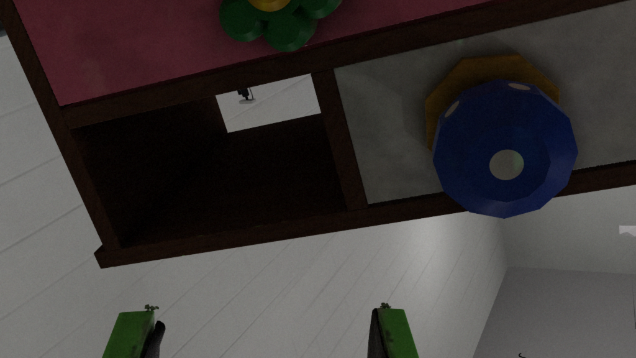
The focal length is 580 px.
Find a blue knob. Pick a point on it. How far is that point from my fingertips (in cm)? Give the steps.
Where the fingertips would meet: pixel (269, 330), depth: about 15.4 cm
Blue knob: pixel (492, 151), depth: about 15.6 cm
Forward = object depth - fingertip depth = 15.6 - 15.4 = 0.2 cm
Right of the fingertips: about 6.0 cm
Down from the fingertips: about -4.8 cm
Total distance = sqrt(forward^2 + right^2 + down^2) = sqrt(0.2^2 + 6.0^2 + (-4.8)^2) = 7.7 cm
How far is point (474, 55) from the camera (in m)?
0.18
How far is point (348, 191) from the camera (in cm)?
21.2
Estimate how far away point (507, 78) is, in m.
0.18
